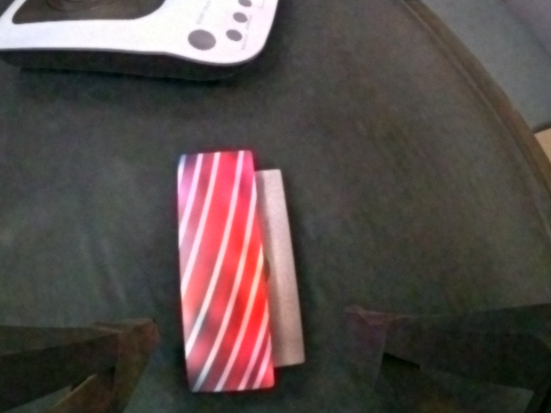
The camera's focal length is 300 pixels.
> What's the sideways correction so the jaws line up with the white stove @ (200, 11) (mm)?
Seen from the wrist camera, the white stove @ (200, 11) is offset from the fingertips by 22 mm to the left.
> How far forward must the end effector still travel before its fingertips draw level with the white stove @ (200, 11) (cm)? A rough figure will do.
The approach depth from the fingertips to the white stove @ (200, 11) is about 4 cm.
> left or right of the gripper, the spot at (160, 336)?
The spot at (160, 336) is positioned to the gripper's left.
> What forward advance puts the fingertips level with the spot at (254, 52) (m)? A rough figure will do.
The axial distance from the jaws to the spot at (254, 52) is 0.04 m.
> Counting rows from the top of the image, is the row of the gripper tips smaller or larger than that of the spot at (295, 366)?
The row number is smaller for the gripper tips.
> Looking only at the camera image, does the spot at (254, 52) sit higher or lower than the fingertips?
In the camera image, the spot at (254, 52) appears higher than the fingertips.
